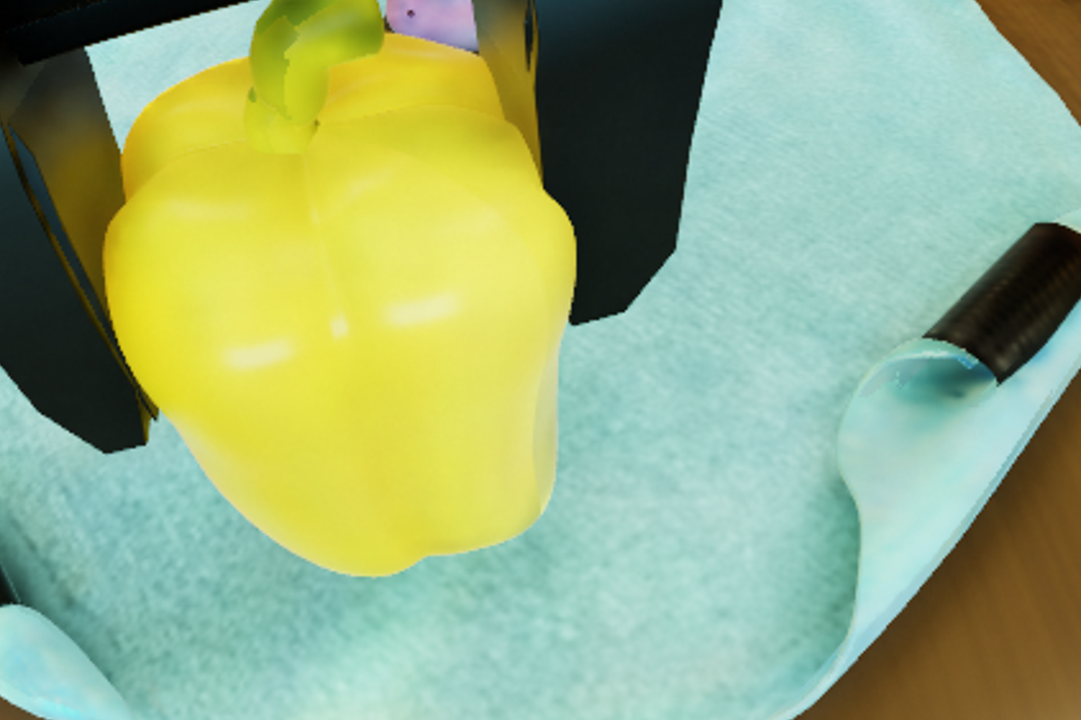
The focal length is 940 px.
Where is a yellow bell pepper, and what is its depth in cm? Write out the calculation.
Pixel: (382, 365)
Endpoints: (148, 395), (542, 188)
Apparent size = sqrt((542 - 148)^2 + (395 - 188)^2) = 445 px
Physical size: about 3.8 cm
Depth = focal length * physical size / apparent size = 940 * 3.8 / 445 = 8.0 cm
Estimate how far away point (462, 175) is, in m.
0.077
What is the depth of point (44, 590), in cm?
13.3
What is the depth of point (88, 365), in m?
0.075
